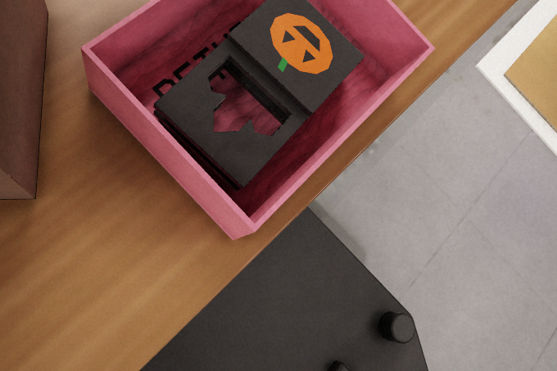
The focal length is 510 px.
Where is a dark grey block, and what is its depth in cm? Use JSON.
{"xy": [296, 74], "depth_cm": 28.6}
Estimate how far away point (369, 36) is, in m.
0.336
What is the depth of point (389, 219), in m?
1.327
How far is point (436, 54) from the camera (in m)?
0.374
